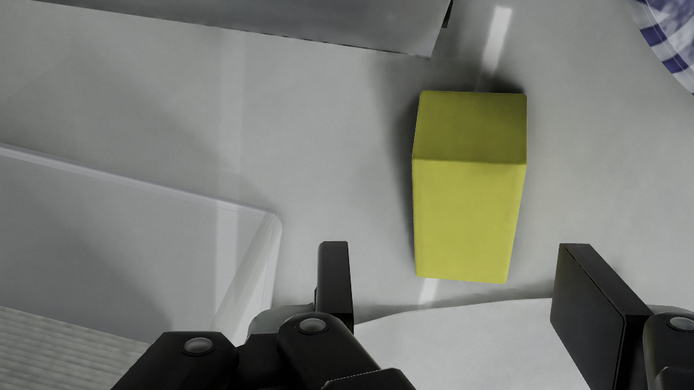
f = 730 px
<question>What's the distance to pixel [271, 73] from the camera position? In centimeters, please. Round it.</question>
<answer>21 centimetres</answer>
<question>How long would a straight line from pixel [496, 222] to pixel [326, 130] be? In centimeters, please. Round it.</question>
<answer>6 centimetres</answer>
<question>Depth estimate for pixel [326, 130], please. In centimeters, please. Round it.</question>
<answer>22 centimetres</answer>
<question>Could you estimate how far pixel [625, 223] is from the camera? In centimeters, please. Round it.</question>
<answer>22 centimetres</answer>
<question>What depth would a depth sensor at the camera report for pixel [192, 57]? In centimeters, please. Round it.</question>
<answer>21 centimetres</answer>
